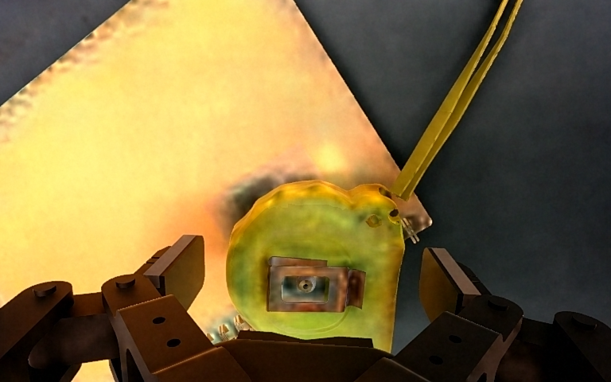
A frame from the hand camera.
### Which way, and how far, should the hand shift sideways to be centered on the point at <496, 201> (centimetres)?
Should be 8.3 centimetres right.

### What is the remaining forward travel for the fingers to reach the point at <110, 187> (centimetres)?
That'd be 1.7 centimetres.

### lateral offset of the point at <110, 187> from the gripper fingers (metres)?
From here, 0.091 metres left.

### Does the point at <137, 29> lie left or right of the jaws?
Left, I think.

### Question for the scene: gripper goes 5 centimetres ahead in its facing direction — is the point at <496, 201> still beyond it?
nope

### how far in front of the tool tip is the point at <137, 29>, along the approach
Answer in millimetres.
I'd say 17 millimetres.

